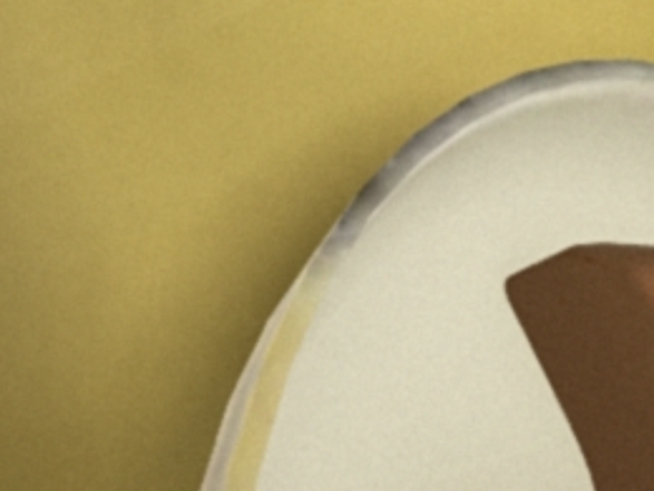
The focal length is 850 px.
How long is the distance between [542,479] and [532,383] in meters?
0.017

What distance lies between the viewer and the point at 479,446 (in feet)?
0.468

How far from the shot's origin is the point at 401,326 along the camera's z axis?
14.2 cm

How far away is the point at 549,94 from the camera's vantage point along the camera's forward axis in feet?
0.461

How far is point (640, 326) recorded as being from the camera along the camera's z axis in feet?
0.461

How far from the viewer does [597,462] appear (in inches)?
5.92

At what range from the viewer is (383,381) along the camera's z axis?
0.450ft

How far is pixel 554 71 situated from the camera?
0.139m

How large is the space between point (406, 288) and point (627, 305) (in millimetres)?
35

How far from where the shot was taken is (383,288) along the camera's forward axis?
14.1cm

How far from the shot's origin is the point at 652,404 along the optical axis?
0.463 ft

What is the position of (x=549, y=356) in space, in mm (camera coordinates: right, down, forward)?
(39, 20, 153)

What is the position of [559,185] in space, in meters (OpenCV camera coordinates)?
(0.044, -0.011, 0.168)

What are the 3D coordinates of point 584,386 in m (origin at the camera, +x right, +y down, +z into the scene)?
(0.044, 0.025, 0.149)

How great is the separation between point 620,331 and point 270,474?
63 mm

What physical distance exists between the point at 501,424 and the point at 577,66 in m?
0.060

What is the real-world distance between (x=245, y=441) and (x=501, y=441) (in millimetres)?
71
